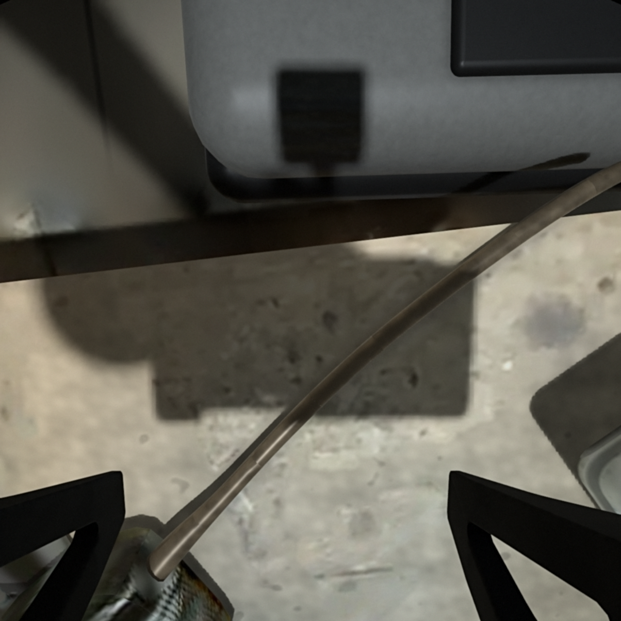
Question: Say whether pixel <262, 183> sits closer to the lens than pixel <451, 285> does. Reply YES or NO.
Answer: NO

Question: Next: pixel <493, 596> or pixel <581, 53>, which is closer to the camera? Tell me briefly.
Answer: Should be pixel <493, 596>.

Question: Depth reading at pixel <118, 559>? Answer in a sentence.
Answer: The camera is 18.0 centimetres from pixel <118, 559>.

Question: please estimate depth for pixel <559, 7>
Tell me briefly.
Answer: Maybe 20.0 centimetres.

